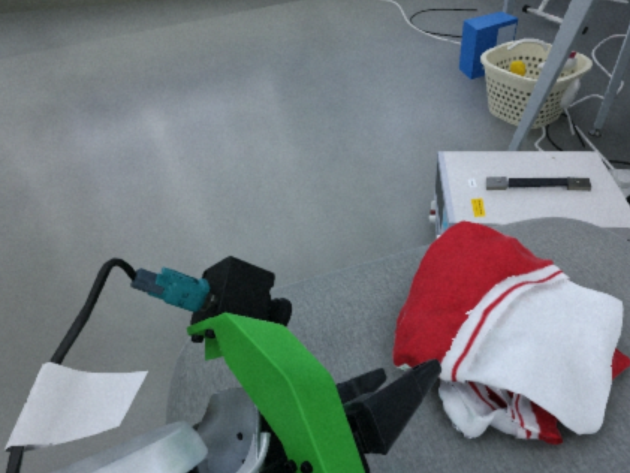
> Taking depth into account, what's the distance between the point at <112, 289> and the point at <410, 142>? Answer in cm. No need to be exact.
89 cm
> Which one is closer up, the point at <448, 77> or the point at <273, 216>?
The point at <273, 216>
> Can you see whether the point at <350, 246> or the point at <410, 142> is farther from the camera?
The point at <410, 142>
> Could you estimate how far the point at <485, 433> is from the camera? Answer in cm. No need to be exact.
34 cm
> distance camera the point at <112, 289>
Answer in cm. No need to be exact.
105 cm
> Tell me the distance from the viewpoint to the point at <322, 237>. Answer in cm. No need to be exact.
109 cm
> What is the direct line distance between the point at <322, 237> and the point at <485, 433>? Answer in cm. No need to be exact.
78 cm
